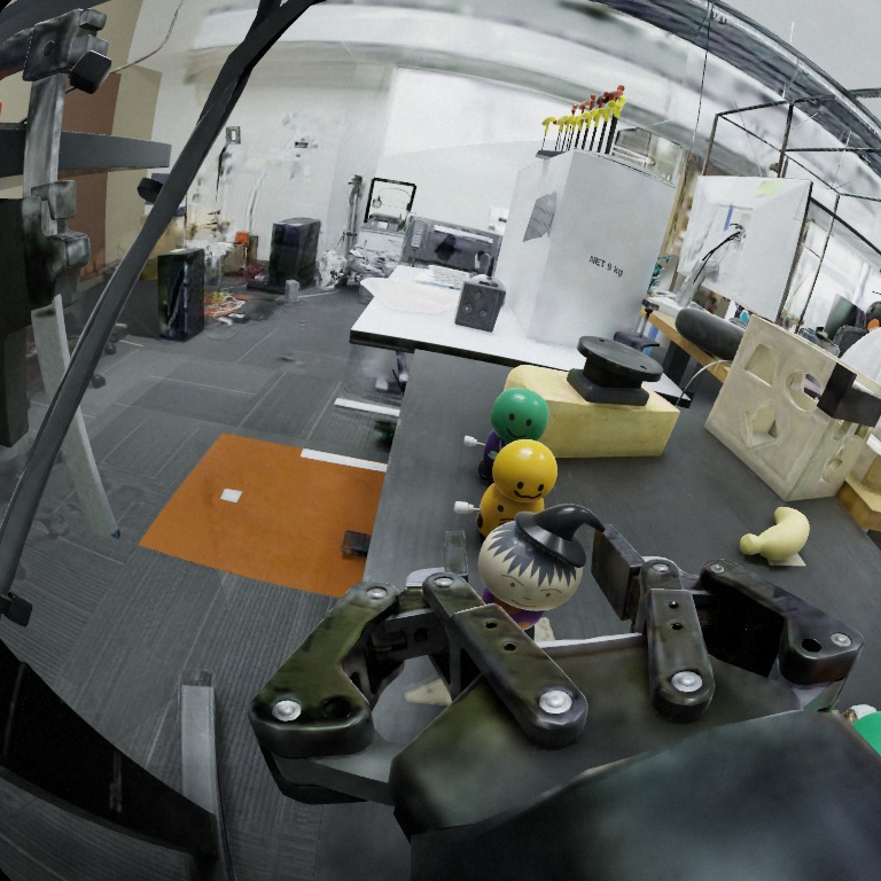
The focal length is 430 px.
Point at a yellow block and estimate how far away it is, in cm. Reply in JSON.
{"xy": [585, 402], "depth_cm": 30.0}
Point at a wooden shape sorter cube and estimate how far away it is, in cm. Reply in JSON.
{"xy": [801, 468], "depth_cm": 32.0}
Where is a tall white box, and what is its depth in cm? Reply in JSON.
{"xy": [558, 248], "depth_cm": 78.7}
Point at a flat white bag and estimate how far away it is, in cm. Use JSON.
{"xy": [379, 287], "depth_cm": 102.3}
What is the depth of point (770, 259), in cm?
81.4
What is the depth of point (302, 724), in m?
0.062
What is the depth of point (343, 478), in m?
1.415
